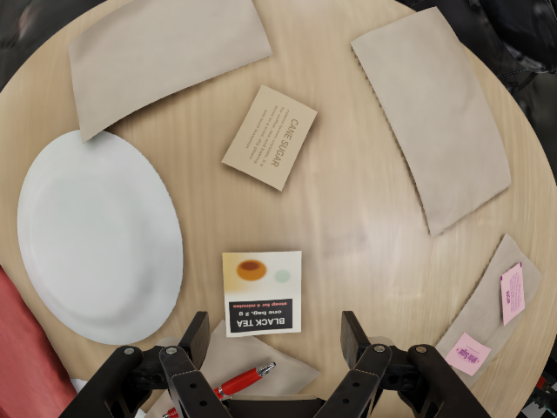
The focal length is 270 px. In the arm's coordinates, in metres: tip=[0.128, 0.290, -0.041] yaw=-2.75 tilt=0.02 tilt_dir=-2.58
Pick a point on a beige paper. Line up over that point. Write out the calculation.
Beige paper: pixel (197, 33)
Spot straight below the gripper: (275, 298)
Error right in the picture ≈ -0.057 m
Error up in the picture ≈ 0.198 m
Picture right, in the arm's axes = (cos(yaw), sin(yaw)) = (cos(-2.75), sin(-2.75)) = (-0.924, -0.382)
Picture up, in the arm's axes = (-sin(yaw), cos(yaw)) = (0.382, -0.924)
Move = error right * picture right + error up * picture up = -0.057 * (-0.924, -0.382) + 0.198 * (0.382, -0.924) = (0.128, -0.161) m
Goal = tip + move = (0.128, 0.290) + (0.128, -0.161) = (0.256, 0.129) m
Distance to move = sqrt(0.128^2 + (-0.161)^2) = 0.206 m
Lined up before the move (within 0.02 m)? 0.206 >= 0.02, so no
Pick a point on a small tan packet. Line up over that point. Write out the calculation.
Small tan packet: pixel (284, 127)
Spot straight below the gripper: (275, 298)
Error right in the picture ≈ 0.007 m
Error up in the picture ≈ 0.119 m
Picture right, in the arm's axes = (cos(yaw), sin(yaw)) = (cos(-2.75), sin(-2.75)) = (-0.924, -0.382)
Picture up, in the arm's axes = (-sin(yaw), cos(yaw)) = (0.382, -0.924)
Move = error right * picture right + error up * picture up = 0.007 * (-0.924, -0.382) + 0.119 * (0.382, -0.924) = (0.039, -0.113) m
Goal = tip + move = (0.128, 0.290) + (0.039, -0.113) = (0.167, 0.177) m
Distance to move = sqrt(0.039^2 + (-0.113)^2) = 0.120 m
Lined up before the move (within 0.02 m)? 0.120 >= 0.02, so no
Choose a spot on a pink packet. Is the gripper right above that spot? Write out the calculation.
Pink packet: pixel (513, 283)
Spot straight below the gripper: (275, 298)
Error right in the picture ≈ 0.235 m
Error up in the picture ≈ -0.010 m, after correcting for the viewing angle (in raw pixels, the point is above the landing spot)
Picture right, in the arm's axes = (cos(yaw), sin(yaw)) = (cos(-2.75), sin(-2.75)) = (-0.924, -0.382)
Picture up, in the arm's axes = (-sin(yaw), cos(yaw)) = (0.382, -0.924)
Move = error right * picture right + error up * picture up = 0.235 * (-0.924, -0.382) + (-0.010) * (0.382, -0.924) = (-0.221, -0.081) m
Goal = tip + move = (0.128, 0.290) + (-0.221, -0.081) = (-0.093, 0.209) m
Distance to move = sqrt((-0.221)^2 + (-0.081)^2) = 0.235 m
Lined up (within 0.02 m)? 0.235 >= 0.02, so no
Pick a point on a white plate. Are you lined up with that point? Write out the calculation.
White plate: pixel (124, 232)
Spot straight below the gripper: (275, 298)
Error right in the picture ≈ -0.109 m
Error up in the picture ≈ 0.049 m
Picture right, in the arm's axes = (cos(yaw), sin(yaw)) = (cos(-2.75), sin(-2.75)) = (-0.924, -0.382)
Picture up, in the arm's axes = (-sin(yaw), cos(yaw)) = (0.382, -0.924)
Move = error right * picture right + error up * picture up = -0.109 * (-0.924, -0.382) + 0.049 * (0.382, -0.924) = (0.119, -0.004) m
Goal = tip + move = (0.128, 0.290) + (0.119, -0.004) = (0.247, 0.286) m
Distance to move = sqrt(0.119^2 + (-0.004)^2) = 0.119 m
Lined up (within 0.02 m)? 0.119 >= 0.02, so no
